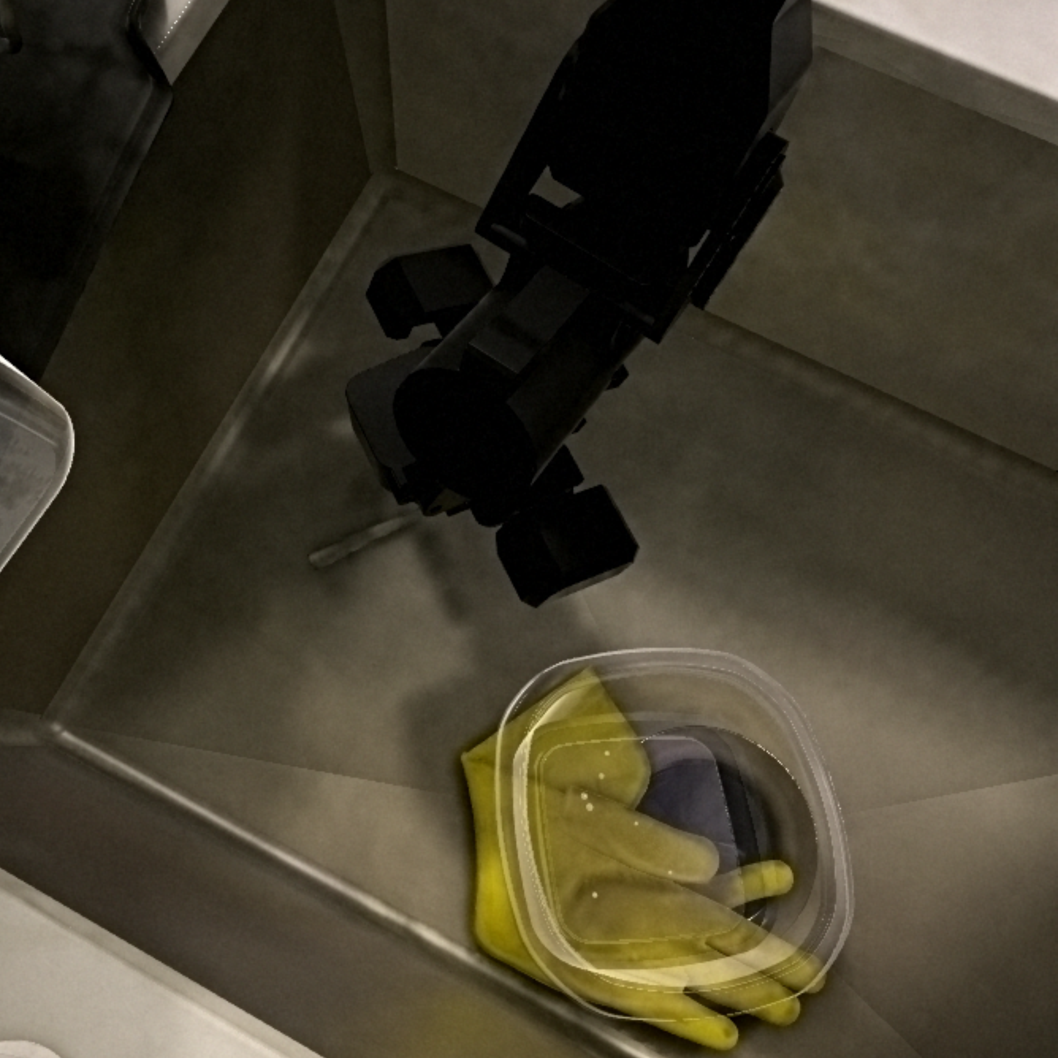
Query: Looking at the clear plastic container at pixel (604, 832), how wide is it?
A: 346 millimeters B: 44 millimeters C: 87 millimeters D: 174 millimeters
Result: D
